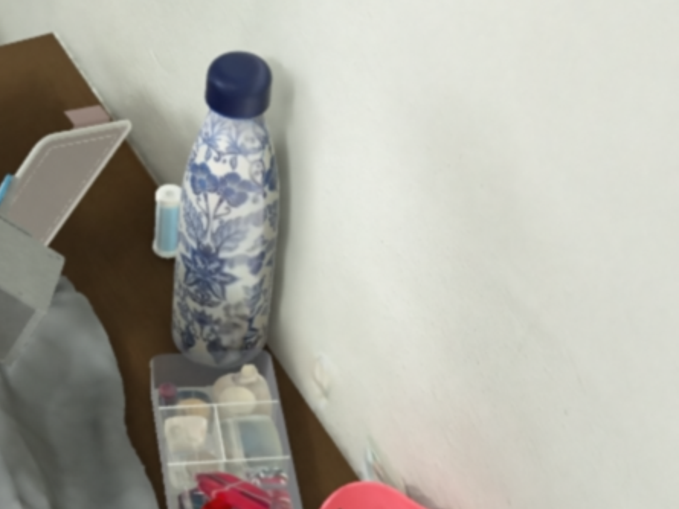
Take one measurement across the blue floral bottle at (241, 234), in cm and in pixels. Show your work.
Physical size: about 7.4 cm
Edge pixels: (177, 229), (276, 237)
Apparent size = sqrt((276 - 177)^2 + (237 - 229)^2) = 99 px
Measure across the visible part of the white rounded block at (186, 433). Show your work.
Physical size: about 2.9 cm
Edge pixels: (165, 433), (205, 433)
Apparent size = 205 - 165 = 40 px
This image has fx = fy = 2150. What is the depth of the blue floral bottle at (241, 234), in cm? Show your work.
Depth = focal length * physical size / apparent size = 2150 * 7.4 / 99 = 160.7 cm
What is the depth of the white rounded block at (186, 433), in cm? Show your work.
Depth = focal length * physical size / apparent size = 2150 * 2.9 / 40 = 155.9 cm
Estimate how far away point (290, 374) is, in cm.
166.9
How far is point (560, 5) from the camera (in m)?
1.211
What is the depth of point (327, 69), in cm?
149.5
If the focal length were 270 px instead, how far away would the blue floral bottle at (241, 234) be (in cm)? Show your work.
Depth = focal length * physical size / apparent size = 270 * 7.4 / 99 = 20.2 cm
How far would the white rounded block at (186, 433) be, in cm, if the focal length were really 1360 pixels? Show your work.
Depth = focal length * physical size / apparent size = 1360 * 2.9 / 40 = 98.6 cm
